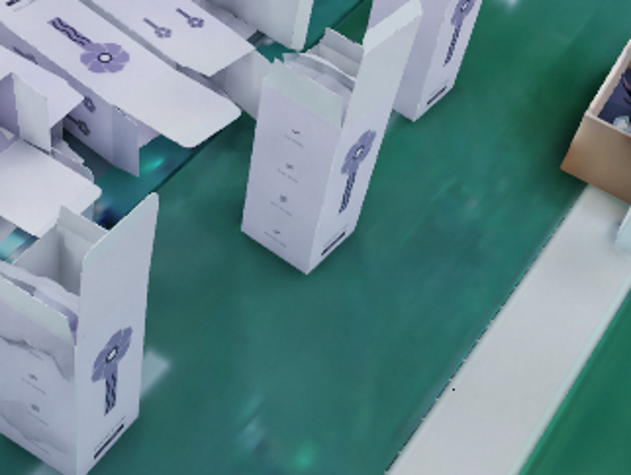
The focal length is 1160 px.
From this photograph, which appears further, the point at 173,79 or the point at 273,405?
the point at 173,79

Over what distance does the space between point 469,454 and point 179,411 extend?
0.220 m

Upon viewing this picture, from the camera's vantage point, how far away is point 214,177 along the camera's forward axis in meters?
1.021

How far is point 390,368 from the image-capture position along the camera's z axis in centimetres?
91.1

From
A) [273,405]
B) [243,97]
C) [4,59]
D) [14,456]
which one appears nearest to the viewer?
[14,456]

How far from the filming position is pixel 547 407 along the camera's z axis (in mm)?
904

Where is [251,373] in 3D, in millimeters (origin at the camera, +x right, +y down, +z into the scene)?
(-49, 105, 887)

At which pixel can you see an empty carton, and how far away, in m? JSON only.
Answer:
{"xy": [51, 24], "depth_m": 1.006}

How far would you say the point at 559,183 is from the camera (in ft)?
3.557

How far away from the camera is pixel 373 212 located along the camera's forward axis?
102.2cm

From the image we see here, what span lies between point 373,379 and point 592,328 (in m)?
0.200

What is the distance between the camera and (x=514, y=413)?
2.938 feet

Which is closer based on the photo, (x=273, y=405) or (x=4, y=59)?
(x=273, y=405)

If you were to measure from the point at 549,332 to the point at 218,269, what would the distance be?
0.278 meters

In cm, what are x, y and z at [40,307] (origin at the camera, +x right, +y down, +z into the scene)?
(-16.0, 4.0, 66.8)

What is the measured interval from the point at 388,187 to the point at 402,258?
84mm

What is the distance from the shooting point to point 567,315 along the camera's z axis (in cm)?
97.2

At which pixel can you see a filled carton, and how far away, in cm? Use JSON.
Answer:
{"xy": [110, 258], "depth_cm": 65.3}

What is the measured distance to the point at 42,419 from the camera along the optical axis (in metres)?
0.766
